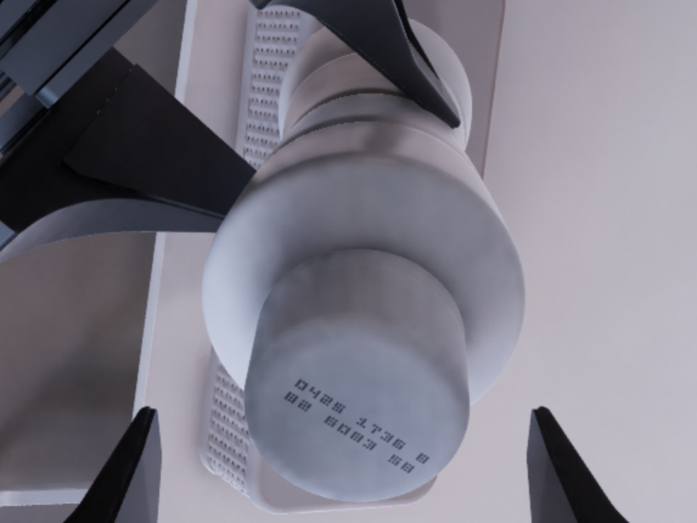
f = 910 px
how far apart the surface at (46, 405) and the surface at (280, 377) approximately 1.068 m
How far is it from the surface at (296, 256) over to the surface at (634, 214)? approximately 0.381 m
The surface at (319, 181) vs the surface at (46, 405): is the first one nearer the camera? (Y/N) Y
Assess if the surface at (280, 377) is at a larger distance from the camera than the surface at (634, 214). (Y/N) N
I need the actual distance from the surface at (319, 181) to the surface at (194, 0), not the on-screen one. approximately 0.241 m
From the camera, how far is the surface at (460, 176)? approximately 0.178 m
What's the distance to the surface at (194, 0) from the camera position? approximately 0.385 m
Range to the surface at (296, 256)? approximately 0.171 m
